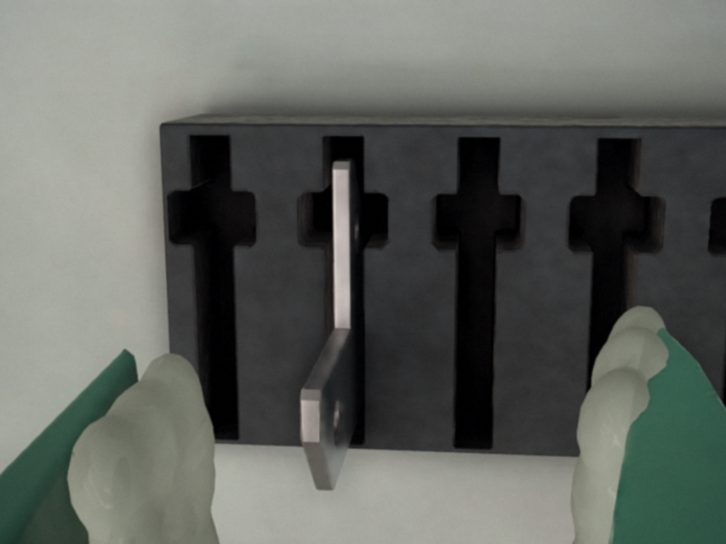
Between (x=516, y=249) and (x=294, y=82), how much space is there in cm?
3.6

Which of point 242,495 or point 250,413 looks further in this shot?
point 242,495

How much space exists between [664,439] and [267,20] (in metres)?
0.08

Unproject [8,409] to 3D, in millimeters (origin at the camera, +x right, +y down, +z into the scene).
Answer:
(-49, 19, 142)

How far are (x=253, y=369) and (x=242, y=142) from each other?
2.6 centimetres

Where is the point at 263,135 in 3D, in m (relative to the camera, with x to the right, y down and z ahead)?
(-0.011, -0.015, 0.113)

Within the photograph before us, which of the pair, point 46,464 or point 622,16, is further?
point 622,16

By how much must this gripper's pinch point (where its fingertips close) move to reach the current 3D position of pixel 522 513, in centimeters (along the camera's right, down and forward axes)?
(1.6, 1.2, 5.0)

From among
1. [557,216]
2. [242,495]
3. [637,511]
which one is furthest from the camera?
[242,495]

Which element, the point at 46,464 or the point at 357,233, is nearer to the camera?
the point at 46,464

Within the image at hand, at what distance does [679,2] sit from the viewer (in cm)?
12.1

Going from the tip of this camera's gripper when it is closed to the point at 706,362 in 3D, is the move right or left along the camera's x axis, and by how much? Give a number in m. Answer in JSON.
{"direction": "right", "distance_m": 0.033}

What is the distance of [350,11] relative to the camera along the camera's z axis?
0.13 m

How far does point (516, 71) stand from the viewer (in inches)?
4.92

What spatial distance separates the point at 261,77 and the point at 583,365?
2.09 inches

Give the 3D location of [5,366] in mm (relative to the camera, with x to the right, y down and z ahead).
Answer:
(-49, 13, 141)

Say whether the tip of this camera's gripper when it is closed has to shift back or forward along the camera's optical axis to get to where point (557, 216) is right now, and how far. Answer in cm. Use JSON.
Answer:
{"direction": "forward", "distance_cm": 2.4}

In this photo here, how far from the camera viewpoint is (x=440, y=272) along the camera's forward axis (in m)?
0.11

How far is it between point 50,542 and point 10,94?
3.37 inches

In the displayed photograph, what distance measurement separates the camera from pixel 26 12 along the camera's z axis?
0.13 metres

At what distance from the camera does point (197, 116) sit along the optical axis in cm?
12.4

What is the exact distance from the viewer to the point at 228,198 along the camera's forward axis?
12.6 centimetres

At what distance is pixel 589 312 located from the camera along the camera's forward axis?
11.3 centimetres

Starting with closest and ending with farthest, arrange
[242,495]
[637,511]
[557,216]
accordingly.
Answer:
[637,511] → [557,216] → [242,495]

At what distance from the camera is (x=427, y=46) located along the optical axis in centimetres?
12.5

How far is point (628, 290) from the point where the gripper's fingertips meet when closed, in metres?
0.04

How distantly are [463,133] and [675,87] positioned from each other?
3.1 centimetres
